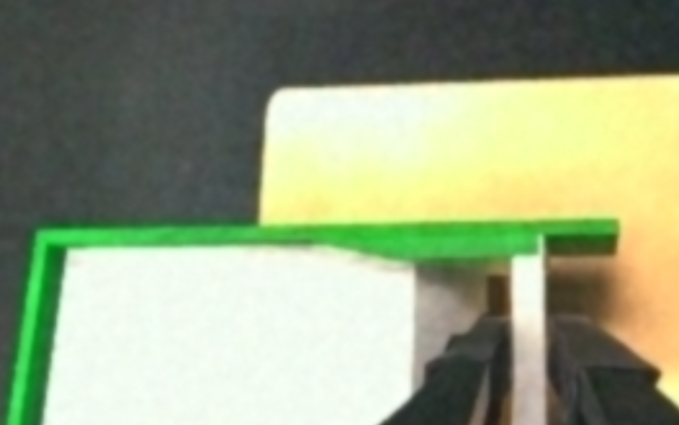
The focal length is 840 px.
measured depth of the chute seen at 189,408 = 20.5 cm.
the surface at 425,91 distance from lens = 24.7 cm.
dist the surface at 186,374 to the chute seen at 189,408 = 0.7 cm.
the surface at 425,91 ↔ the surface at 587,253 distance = 7.1 cm.
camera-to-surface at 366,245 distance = 19.1 cm.
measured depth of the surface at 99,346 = 21.4 cm.
